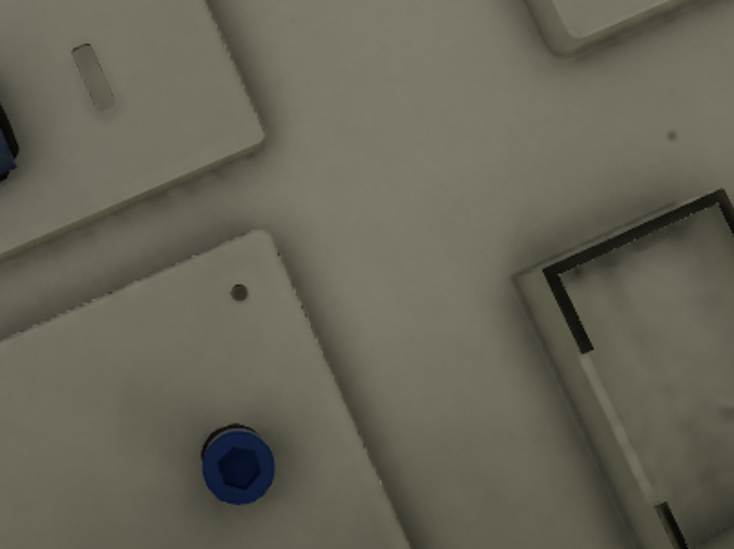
How broad is the small blue cylinder located at (238,478)?
(A) 27 millimetres
(B) 13 millimetres
B
Can you tell how far the small blue cylinder located at (238,478) is from the camera?
(A) 123 millimetres
(B) 190 millimetres
B
